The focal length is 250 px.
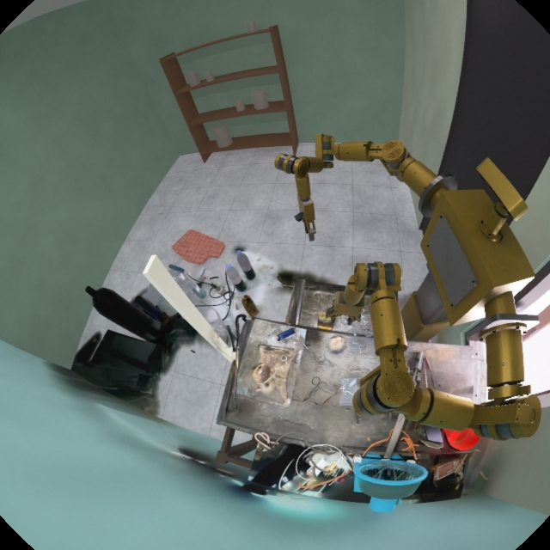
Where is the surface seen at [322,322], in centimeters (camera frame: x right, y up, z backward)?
(20.8, -20.8, -107.3)

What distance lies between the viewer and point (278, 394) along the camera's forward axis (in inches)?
33.41

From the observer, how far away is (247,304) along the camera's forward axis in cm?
166.5

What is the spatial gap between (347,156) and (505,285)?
2.381 ft

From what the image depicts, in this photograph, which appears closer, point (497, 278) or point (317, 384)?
point (497, 278)

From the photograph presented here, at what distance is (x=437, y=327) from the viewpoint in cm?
86.6

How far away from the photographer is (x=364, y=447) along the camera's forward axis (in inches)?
27.16

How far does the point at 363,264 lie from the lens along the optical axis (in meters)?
0.552

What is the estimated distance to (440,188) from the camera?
0.638 metres

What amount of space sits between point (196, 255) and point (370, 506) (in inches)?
84.19

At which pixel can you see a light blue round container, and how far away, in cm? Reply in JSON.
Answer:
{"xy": [367, 473], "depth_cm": 59.2}

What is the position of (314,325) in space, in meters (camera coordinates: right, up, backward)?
(0.177, -0.223, -1.091)

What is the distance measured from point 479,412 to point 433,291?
446 millimetres

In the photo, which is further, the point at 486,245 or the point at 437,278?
the point at 437,278

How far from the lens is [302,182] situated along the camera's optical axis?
2.769 feet

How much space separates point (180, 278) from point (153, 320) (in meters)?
0.493

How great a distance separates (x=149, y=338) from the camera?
5.609ft

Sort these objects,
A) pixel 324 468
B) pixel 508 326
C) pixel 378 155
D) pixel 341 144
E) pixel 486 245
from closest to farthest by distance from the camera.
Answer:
pixel 508 326, pixel 486 245, pixel 324 468, pixel 378 155, pixel 341 144

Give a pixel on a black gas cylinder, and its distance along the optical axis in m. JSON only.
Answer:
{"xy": [115, 310], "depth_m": 1.345}

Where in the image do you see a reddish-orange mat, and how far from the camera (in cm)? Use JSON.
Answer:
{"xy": [212, 247], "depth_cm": 218.5}
